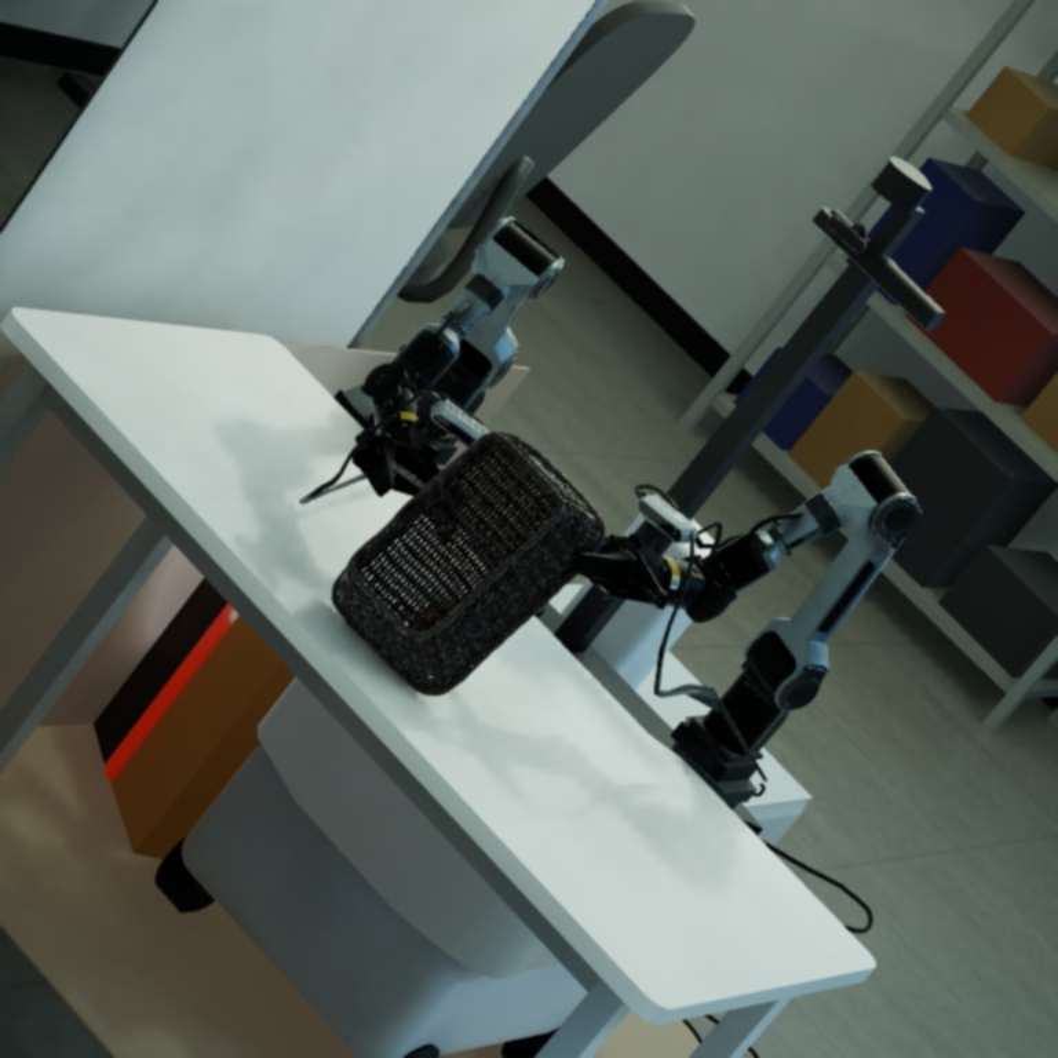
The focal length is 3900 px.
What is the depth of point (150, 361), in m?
4.848
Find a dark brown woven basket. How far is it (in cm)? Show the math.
Pixel: (496, 609)
Edge pixels: (373, 651), (560, 472)
Apparent span = √((560 − 373)² + (651 − 472)²) = 259 px
Physical span ≈ 30.3 cm
Depth = focal length × physical span ÷ apparent span = 3900 × 30.3 ÷ 259 = 456.3 cm
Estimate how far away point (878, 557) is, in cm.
479.8
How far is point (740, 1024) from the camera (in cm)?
477.8
